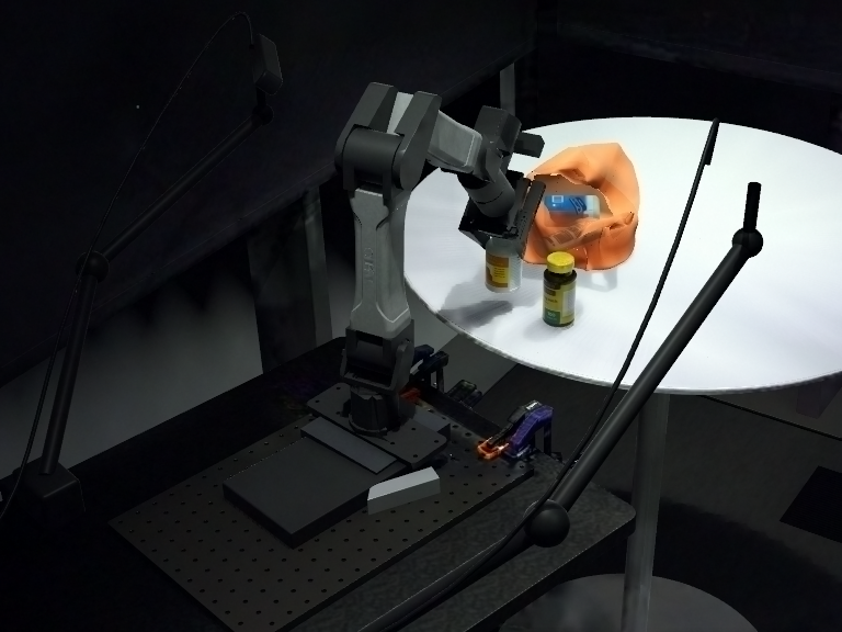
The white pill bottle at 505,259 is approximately 0.05 metres in width.
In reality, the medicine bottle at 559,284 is 0.05 metres wide.
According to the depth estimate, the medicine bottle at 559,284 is 2.09 metres from the camera.
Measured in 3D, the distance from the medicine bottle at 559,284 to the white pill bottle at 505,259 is 0.09 metres.
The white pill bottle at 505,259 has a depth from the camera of 2.12 metres.
